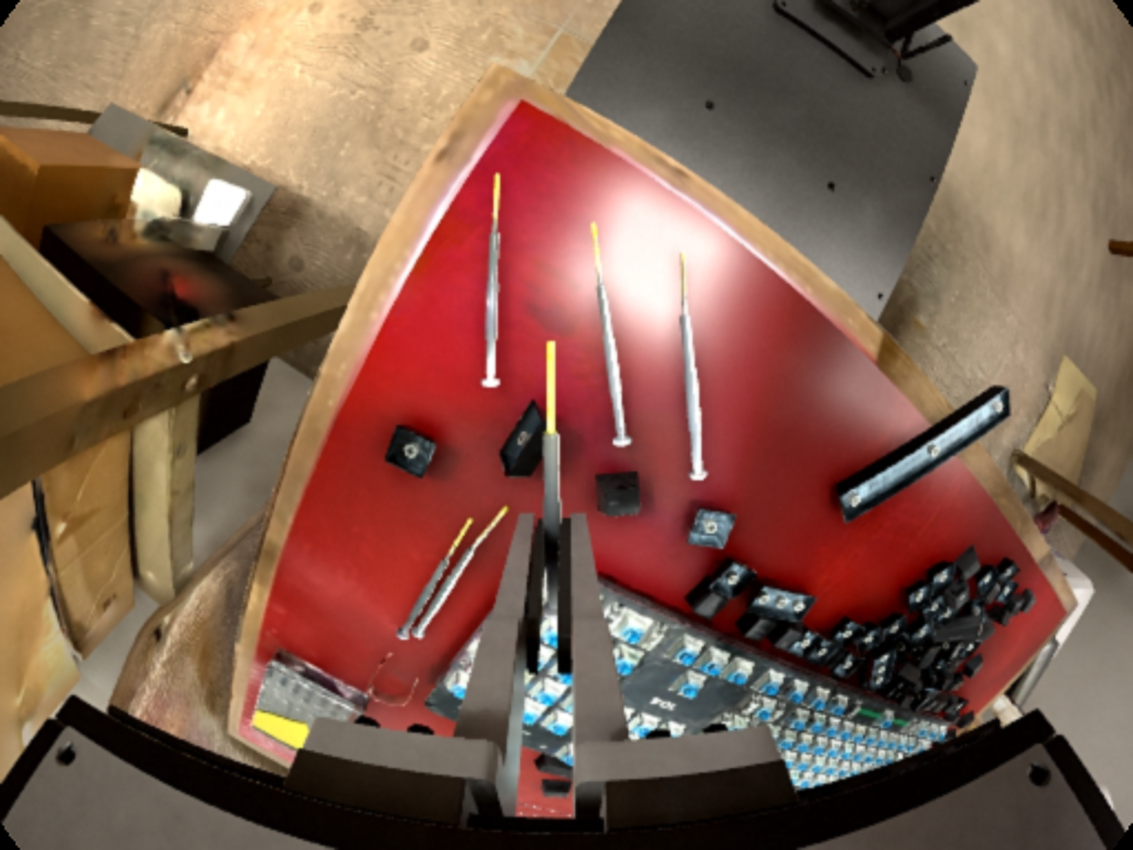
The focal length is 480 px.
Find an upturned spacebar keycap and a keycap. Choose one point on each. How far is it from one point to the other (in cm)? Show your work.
Upturned spacebar keycap: pixel (946, 432), depth ~ 18.5 cm
Keycap: pixel (614, 490), depth ~ 18.8 cm
Offset across the image ~ 17.1 cm
Depth offset = 18.8 - 18.5 = 0.3 cm
Total distance = sqrt(offset across the image**2 + depth offset**2) = sqrt(17.1**2 + 0.3**2) = 17.1 cm
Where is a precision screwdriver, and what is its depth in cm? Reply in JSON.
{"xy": [470, 552], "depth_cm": 20.6}
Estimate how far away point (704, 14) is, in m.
0.418
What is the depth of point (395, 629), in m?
0.231
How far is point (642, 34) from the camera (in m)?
0.433
